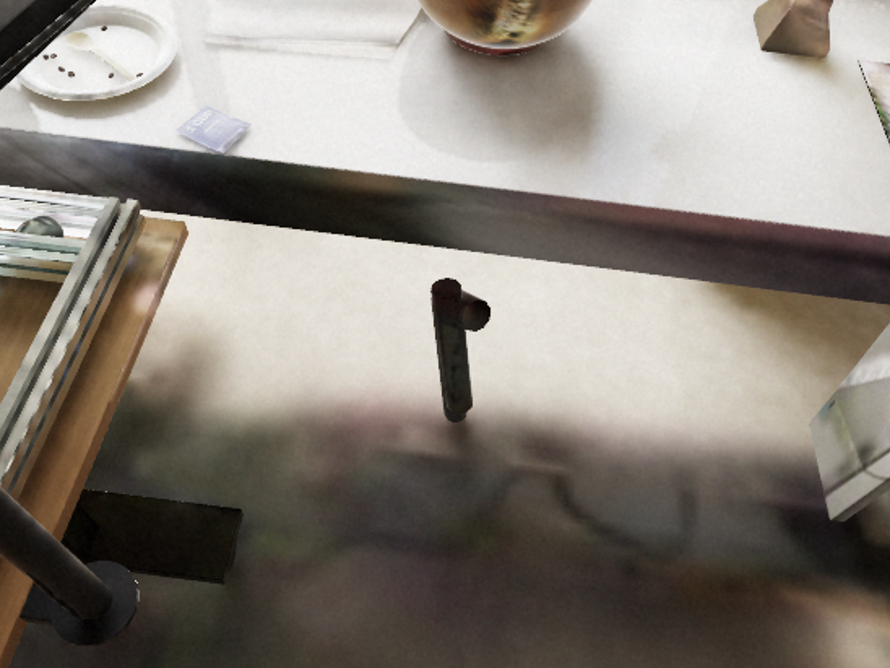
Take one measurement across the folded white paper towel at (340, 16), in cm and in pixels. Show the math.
Real size ≈ 31.4 cm
Endpoints: (211, 8), (417, 21)
Apparent size = √((417 − 211)² + (21 − 8)²) = 206 px
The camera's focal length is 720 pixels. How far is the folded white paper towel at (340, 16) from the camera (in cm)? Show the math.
Distance = focal length × real size / apparent size = 720 × 31.4 / 206 = 109.7 cm
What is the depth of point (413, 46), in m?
1.077
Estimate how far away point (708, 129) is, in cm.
99.2
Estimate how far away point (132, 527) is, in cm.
136.6
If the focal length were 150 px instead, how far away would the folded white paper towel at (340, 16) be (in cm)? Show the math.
Distance = focal length × real size / apparent size = 150 × 31.4 / 206 = 22.9 cm
